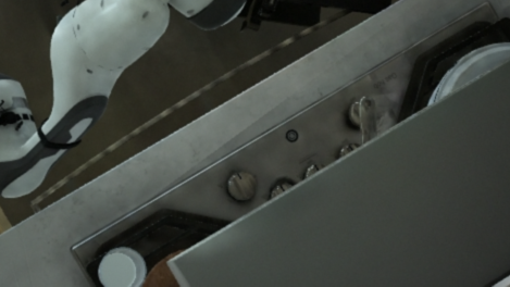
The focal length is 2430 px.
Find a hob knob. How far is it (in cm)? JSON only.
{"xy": [239, 184], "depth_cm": 364.9}
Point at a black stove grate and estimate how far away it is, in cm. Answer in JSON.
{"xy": [187, 225], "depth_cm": 363.1}
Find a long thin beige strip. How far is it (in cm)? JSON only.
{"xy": [331, 19], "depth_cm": 398.8}
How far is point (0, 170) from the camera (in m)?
3.488
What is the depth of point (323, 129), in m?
3.723
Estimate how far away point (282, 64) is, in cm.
469.6
